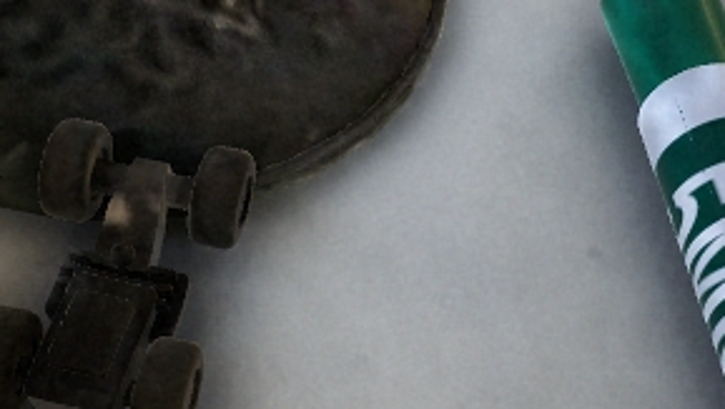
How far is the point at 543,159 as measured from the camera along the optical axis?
0.173 metres

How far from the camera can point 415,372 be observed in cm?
15.2

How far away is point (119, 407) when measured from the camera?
0.455 feet

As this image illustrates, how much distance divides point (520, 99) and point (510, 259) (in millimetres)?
29

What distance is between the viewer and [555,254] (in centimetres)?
16.4

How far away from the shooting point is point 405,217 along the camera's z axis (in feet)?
0.544

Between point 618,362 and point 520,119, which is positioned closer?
point 618,362

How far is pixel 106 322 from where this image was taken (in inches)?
5.48

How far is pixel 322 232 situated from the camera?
16.4 centimetres

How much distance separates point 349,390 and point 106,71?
53 millimetres

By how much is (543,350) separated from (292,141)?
0.144ft

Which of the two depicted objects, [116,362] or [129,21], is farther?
[129,21]

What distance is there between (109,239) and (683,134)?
7.4cm

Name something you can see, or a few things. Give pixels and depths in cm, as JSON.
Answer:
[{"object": "small dark toy vehicle", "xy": [111, 292], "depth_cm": 14.2}]

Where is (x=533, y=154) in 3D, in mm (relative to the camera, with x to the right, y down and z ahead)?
(24, -7, 174)

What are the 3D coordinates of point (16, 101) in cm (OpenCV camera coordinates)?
(-4.5, -1.3, 16.2)

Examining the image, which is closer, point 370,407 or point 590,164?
point 370,407

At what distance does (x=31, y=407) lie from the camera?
0.480 ft
